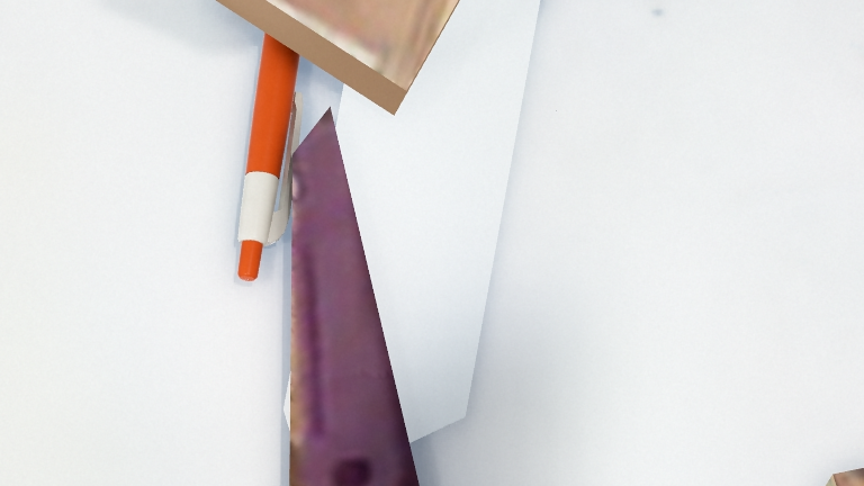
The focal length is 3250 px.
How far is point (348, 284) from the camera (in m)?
0.855
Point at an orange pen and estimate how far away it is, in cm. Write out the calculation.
Position in the image: (259, 217)
Edge pixels: (257, 277), (286, 46)
Size in the image = √((286 − 257)² + (277 − 46)²) = 233 px
True size ≈ 6.5 cm
Distance = focal length × true size / size in the image = 3250 × 6.5 / 233 = 90.7 cm
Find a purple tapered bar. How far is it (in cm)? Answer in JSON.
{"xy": [335, 423], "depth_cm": 84.2}
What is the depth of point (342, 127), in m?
0.879
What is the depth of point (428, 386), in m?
0.857
